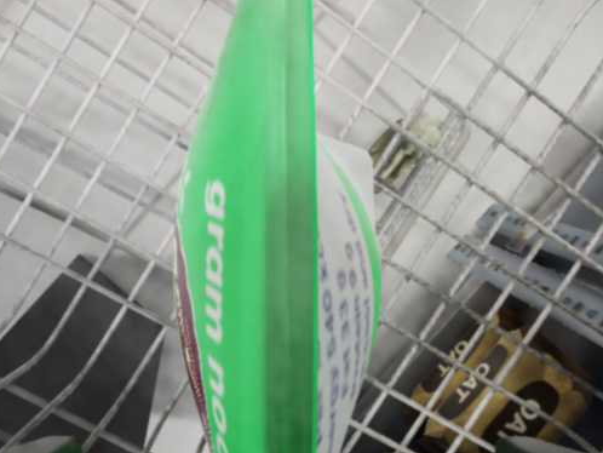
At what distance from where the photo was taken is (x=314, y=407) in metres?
0.09

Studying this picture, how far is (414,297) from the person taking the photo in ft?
3.01

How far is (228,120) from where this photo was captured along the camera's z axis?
0.14 metres

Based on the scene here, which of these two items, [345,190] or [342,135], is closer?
[345,190]

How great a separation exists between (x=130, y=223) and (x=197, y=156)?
2.352 ft

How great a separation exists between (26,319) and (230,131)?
49.8cm

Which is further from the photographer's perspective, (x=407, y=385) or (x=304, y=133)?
(x=407, y=385)

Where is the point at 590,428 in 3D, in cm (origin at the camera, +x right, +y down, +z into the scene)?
(33.8, 23.6, 83.6)

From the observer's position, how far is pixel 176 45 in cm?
37.0

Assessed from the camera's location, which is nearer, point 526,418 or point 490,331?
point 526,418

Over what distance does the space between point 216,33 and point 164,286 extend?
0.31m

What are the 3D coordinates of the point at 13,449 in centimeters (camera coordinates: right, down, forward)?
(-3.3, 2.6, 7.9)

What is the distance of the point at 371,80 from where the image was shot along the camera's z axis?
867 millimetres

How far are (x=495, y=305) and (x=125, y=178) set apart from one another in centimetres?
56.8

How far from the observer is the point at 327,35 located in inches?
33.51

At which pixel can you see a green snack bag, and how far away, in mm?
(293, 317), 109 mm

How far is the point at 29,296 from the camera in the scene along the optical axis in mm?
850

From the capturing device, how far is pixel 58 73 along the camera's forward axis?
67.4 centimetres
